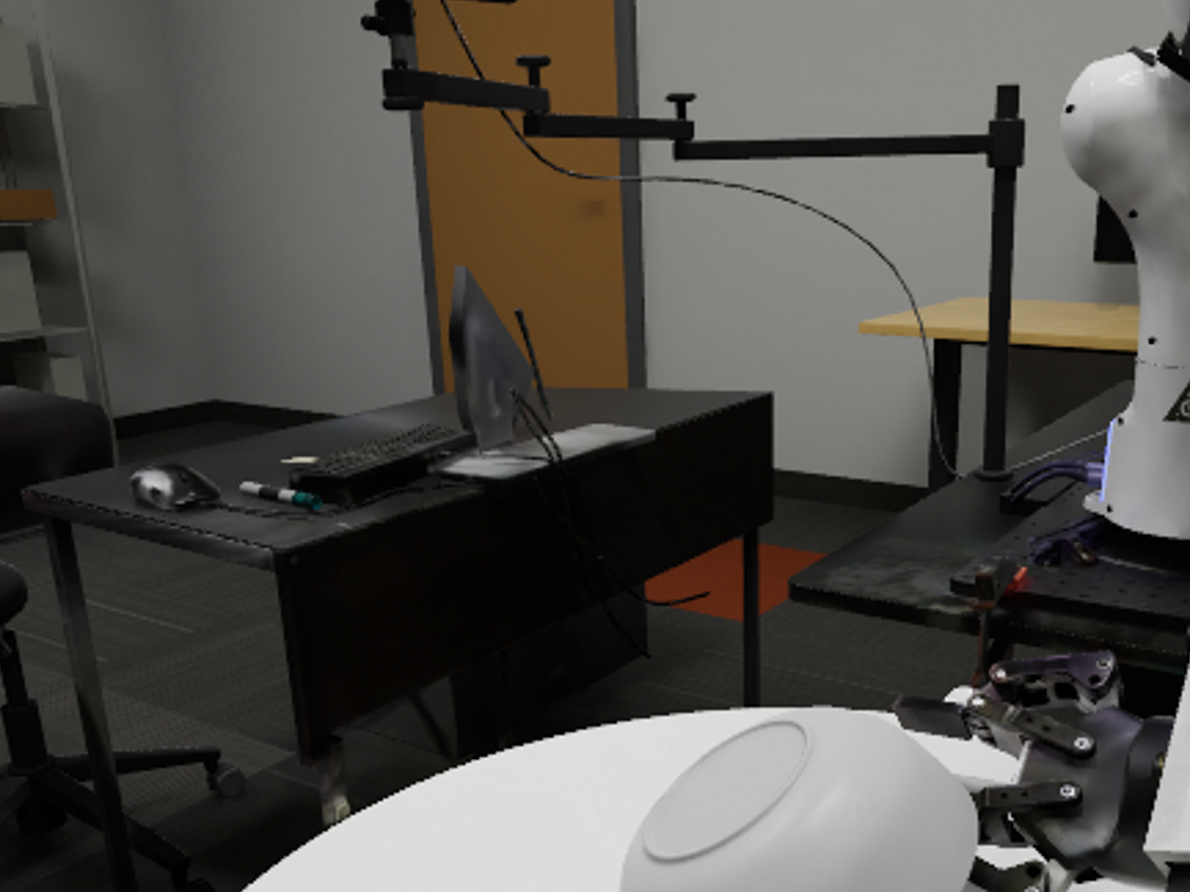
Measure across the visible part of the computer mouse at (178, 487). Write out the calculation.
Real size ≈ 9.5 cm
Edges: (130, 487), (214, 487)
Size in pixels = 214 - 130 = 84 px
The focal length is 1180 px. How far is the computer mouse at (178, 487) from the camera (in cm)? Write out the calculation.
Distance from the camera = focal length × real size / size in pixels = 1180 × 9.5 / 84 = 133.5 cm
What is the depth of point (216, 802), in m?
2.19
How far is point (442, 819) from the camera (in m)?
0.69
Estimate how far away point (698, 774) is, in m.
0.54
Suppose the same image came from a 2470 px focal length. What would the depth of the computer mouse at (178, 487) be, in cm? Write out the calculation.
Distance from the camera = focal length × real size / size in pixels = 2470 × 9.5 / 84 = 279.3 cm
